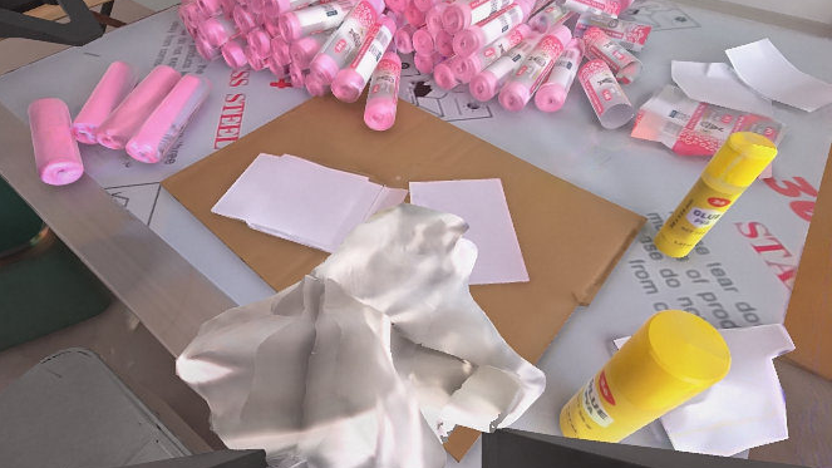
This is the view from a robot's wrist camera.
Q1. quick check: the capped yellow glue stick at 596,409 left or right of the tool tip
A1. Right

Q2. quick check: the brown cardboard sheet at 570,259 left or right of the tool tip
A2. Right

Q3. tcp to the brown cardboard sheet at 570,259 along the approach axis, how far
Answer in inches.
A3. 7.8 inches

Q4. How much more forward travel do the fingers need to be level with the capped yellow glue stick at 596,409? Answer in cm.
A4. 8.5 centimeters

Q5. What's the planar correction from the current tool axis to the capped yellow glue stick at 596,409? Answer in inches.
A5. 3.9 inches to the right and 0.9 inches down

